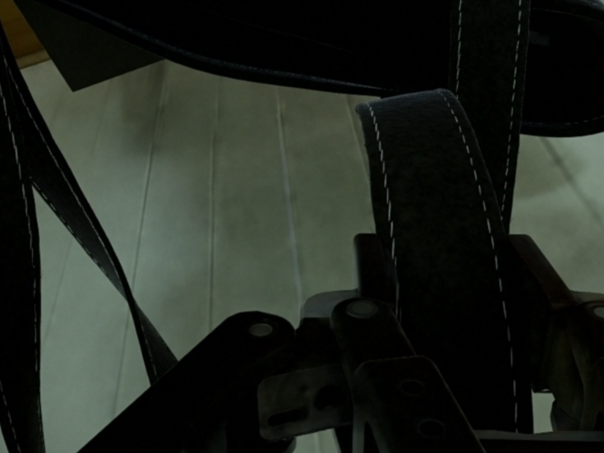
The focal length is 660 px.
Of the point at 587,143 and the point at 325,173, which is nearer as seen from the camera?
the point at 587,143

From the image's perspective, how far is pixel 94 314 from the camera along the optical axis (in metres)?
0.63

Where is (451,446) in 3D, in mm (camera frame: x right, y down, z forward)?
(19, 27, 83)

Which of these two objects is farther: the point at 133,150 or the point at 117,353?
the point at 133,150

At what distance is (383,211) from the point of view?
16.4 centimetres

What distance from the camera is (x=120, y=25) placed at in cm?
29.8

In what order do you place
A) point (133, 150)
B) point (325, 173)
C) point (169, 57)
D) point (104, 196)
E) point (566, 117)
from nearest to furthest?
1. point (169, 57)
2. point (566, 117)
3. point (325, 173)
4. point (104, 196)
5. point (133, 150)

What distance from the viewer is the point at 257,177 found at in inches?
28.16

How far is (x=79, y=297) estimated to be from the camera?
2.150ft

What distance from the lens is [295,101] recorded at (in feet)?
2.65

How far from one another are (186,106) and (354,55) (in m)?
0.57

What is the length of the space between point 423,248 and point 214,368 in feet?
0.23

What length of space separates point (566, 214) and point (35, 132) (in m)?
0.43

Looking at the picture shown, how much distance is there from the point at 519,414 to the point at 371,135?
0.09 meters

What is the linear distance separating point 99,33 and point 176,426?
667 mm

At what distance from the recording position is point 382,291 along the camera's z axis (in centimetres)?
13.4

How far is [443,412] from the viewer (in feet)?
0.29

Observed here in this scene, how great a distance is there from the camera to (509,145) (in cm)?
29.8

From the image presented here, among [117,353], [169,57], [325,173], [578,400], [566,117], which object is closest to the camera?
[578,400]

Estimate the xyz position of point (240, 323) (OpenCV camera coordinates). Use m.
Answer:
(-0.011, 0.017, 0.118)

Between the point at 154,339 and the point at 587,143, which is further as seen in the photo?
the point at 587,143

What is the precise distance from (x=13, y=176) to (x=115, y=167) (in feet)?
2.00

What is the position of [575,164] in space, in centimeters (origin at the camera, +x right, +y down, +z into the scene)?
(24.2, -5.5, 58.7)
